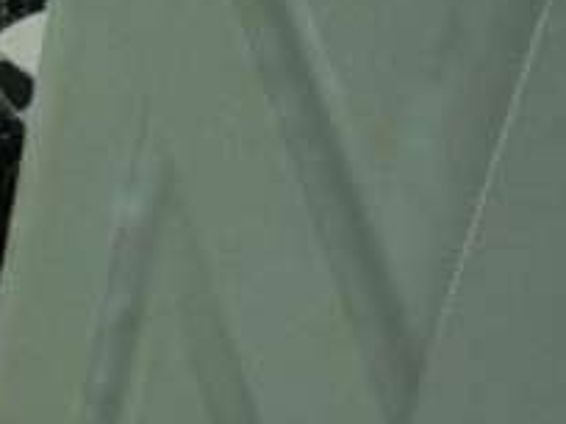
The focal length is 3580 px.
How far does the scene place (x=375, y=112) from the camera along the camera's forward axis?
3.343 ft

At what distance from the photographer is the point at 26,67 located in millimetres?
1952

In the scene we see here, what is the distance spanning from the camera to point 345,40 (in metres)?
1.037

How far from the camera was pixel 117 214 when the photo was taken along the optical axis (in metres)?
1.294

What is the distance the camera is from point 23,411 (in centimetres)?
146.8

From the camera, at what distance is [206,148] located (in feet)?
3.865

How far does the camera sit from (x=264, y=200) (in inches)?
44.24
